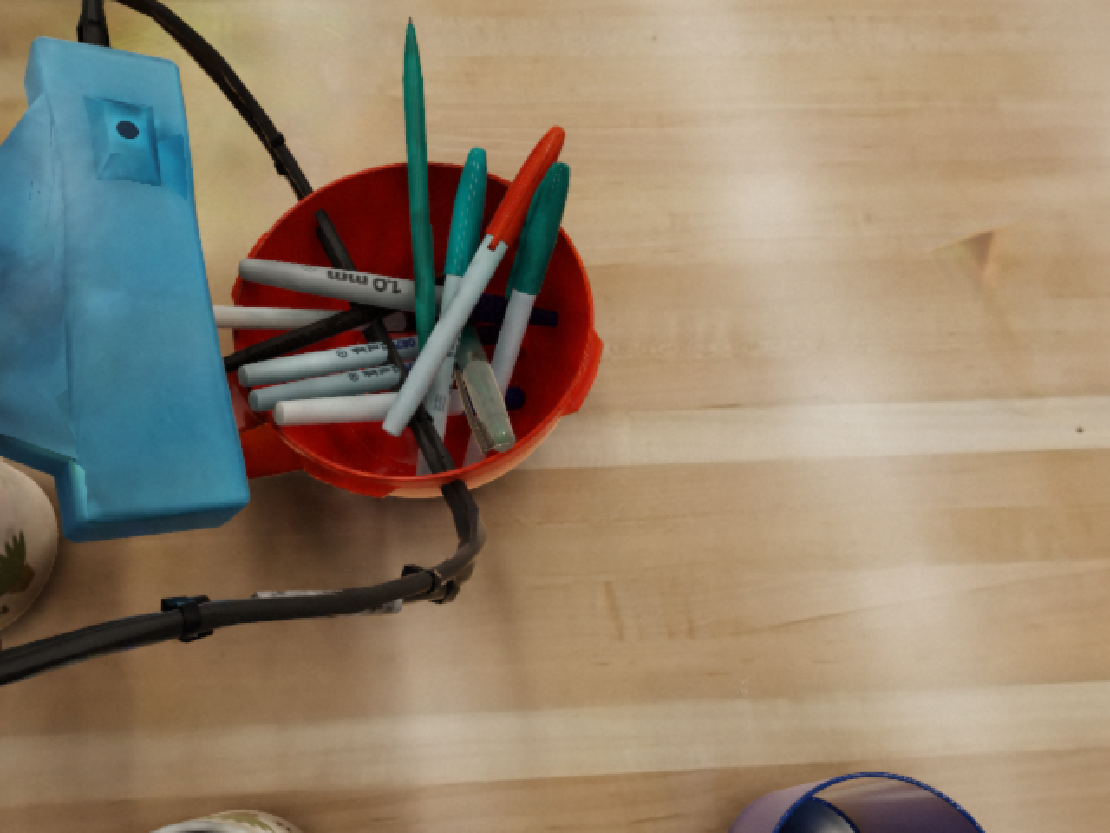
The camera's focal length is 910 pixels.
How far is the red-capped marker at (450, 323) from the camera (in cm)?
35.3
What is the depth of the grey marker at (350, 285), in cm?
34.1
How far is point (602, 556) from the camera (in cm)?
40.2
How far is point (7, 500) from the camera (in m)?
0.355
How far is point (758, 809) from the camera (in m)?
0.332
